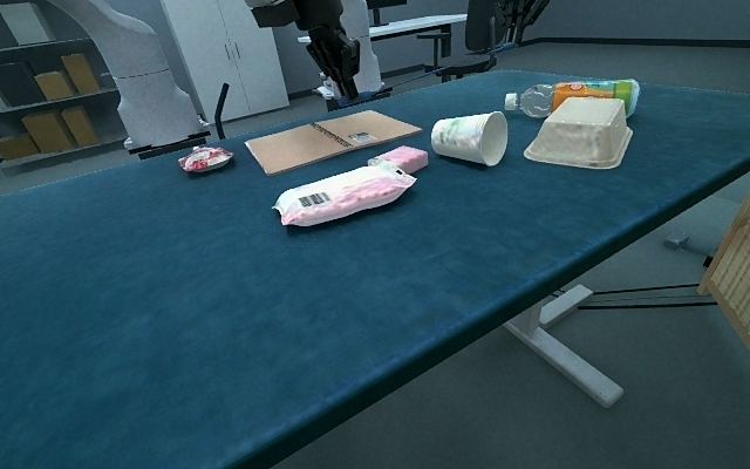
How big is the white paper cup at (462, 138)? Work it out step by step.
Actual size ~ 11.1 cm
Endpoints: (431, 138), (507, 138)
Size in the image = 507 - 431 = 76 px
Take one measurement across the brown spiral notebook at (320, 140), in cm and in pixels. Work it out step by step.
Actual size ~ 29.2 cm
Endpoints: (255, 159), (397, 120)
Size in the image = sqrt((397 - 255)**2 + (159 - 120)**2) = 147 px
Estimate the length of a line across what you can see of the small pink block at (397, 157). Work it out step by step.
Actual size ~ 7.2 cm
Endpoints: (380, 154), (427, 164)
Size in the image = sqrt((427 - 380)**2 + (164 - 154)**2) = 48 px
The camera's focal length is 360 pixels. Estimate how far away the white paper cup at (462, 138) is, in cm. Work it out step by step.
Depth = focal length * actual size / size in the image = 360 * 11.1 / 76 = 52.6 cm
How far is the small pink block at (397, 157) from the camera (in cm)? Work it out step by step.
Depth = focal length * actual size / size in the image = 360 * 7.2 / 48 = 54.0 cm
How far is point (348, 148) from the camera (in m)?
0.622
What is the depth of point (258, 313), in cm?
31.4
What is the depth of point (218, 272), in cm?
37.2
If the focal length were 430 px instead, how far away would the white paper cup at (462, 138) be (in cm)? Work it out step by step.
Depth = focal length * actual size / size in the image = 430 * 11.1 / 76 = 62.8 cm
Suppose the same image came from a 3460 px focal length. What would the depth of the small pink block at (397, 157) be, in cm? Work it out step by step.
Depth = focal length * actual size / size in the image = 3460 * 7.2 / 48 = 519.0 cm
